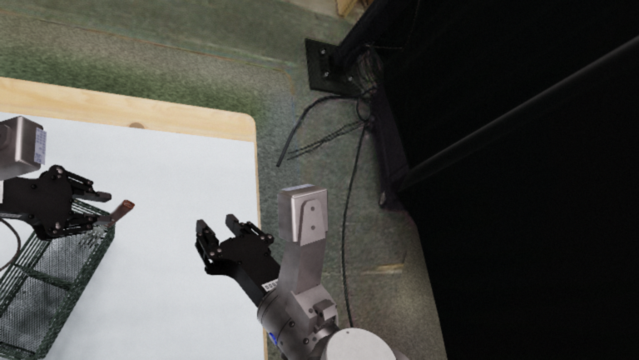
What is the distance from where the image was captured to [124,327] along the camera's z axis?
0.646 metres

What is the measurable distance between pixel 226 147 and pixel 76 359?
1.523 feet

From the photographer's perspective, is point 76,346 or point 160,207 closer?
point 76,346

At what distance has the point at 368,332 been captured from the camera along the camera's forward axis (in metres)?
0.360

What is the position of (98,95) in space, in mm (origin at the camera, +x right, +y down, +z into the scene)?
(-448, -171, 784)

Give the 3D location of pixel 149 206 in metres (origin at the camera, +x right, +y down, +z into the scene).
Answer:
(-0.322, 0.050, 0.733)

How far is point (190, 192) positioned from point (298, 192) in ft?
1.599

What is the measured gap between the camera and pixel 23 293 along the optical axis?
578mm

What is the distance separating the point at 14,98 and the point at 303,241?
687 millimetres

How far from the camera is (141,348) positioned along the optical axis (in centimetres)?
64.5

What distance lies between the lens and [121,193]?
28.30 inches

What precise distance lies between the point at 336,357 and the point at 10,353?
42.6 centimetres

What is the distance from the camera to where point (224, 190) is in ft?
2.661

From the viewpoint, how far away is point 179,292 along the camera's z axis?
2.303ft

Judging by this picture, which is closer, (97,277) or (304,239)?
(304,239)

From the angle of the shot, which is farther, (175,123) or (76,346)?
(175,123)

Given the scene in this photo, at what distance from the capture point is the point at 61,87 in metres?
0.758
